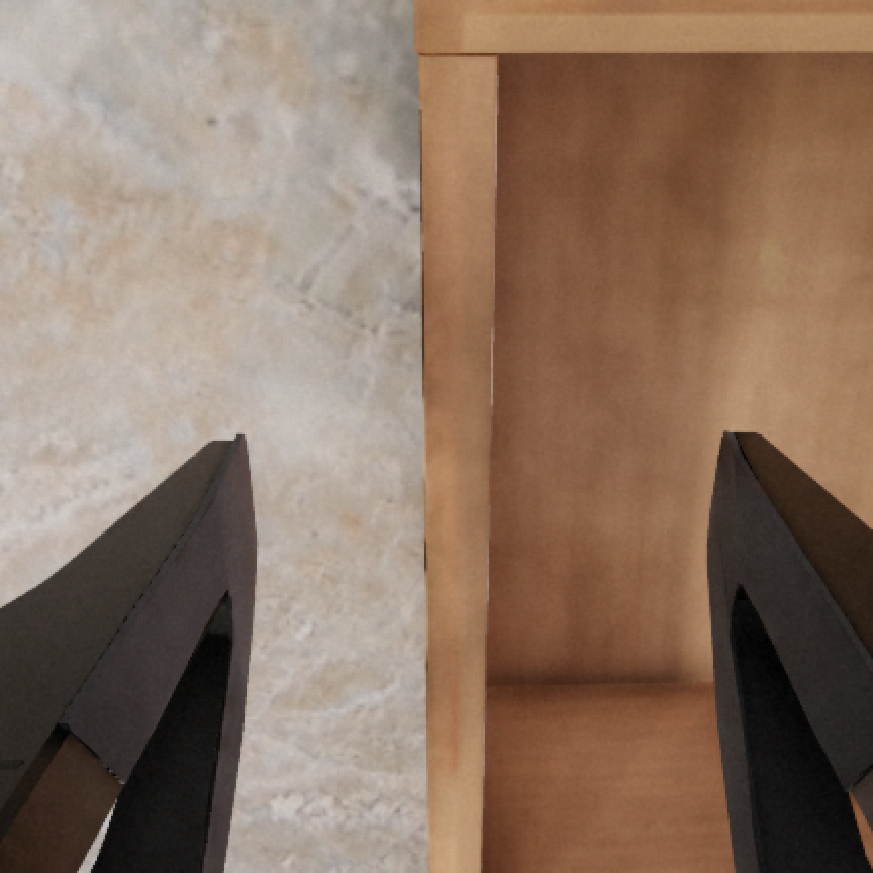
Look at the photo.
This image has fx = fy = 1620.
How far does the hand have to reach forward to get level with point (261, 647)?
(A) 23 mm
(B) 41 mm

B

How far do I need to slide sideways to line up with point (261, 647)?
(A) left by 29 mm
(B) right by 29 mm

A

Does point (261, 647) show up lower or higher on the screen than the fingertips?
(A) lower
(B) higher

A

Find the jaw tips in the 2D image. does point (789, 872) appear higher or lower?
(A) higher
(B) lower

B

